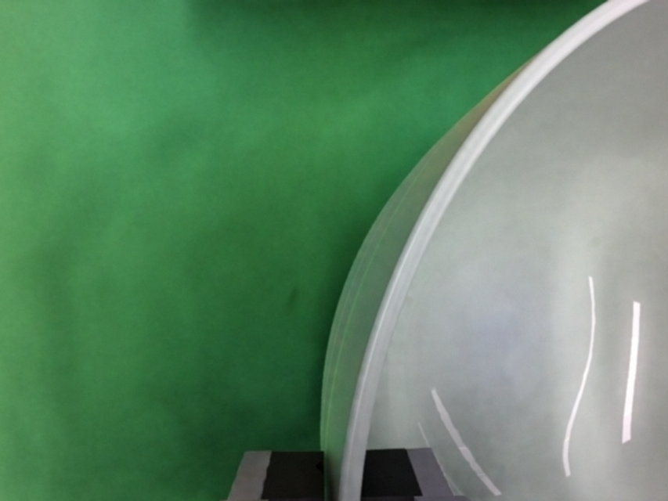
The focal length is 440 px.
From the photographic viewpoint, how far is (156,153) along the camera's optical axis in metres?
0.192

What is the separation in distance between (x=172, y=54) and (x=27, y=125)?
6.5 cm

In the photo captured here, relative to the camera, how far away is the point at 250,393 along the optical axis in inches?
8.29

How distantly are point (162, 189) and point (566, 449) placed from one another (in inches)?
8.06

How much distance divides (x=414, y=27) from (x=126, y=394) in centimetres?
21.7

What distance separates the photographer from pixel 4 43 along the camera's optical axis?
17.7 cm

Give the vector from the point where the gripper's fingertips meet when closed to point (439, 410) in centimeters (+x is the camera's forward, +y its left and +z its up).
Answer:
(8.6, -4.0, -1.7)

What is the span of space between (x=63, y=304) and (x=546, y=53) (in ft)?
0.644

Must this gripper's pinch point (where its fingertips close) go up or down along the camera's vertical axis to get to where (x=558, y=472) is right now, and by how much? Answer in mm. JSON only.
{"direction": "down", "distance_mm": 46}

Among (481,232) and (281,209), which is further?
(281,209)

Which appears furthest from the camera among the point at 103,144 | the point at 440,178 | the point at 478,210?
the point at 103,144

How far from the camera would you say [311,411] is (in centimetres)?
21.8

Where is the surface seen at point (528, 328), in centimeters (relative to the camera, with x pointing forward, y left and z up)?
(18.5, -8.2, -3.3)

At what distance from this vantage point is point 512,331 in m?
0.183

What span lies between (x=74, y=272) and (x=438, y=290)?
0.151 m

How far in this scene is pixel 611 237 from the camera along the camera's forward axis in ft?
0.593

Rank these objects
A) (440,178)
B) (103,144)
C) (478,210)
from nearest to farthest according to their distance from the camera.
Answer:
(440,178), (478,210), (103,144)

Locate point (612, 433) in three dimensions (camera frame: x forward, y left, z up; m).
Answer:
(0.186, -0.117, -0.077)

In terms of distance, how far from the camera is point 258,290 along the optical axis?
208 mm

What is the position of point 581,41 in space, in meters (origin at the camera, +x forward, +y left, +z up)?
(0.071, -0.040, 0.034)

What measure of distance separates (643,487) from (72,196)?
0.259 metres

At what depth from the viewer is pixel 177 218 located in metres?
0.197

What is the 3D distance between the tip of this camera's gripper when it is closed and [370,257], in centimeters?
4.4

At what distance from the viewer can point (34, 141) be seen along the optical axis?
0.594ft

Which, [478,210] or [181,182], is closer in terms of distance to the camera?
[478,210]

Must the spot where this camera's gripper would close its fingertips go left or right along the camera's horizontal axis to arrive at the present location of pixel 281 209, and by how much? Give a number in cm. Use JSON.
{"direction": "left", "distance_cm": 2.5}

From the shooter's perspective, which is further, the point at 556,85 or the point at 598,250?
the point at 598,250
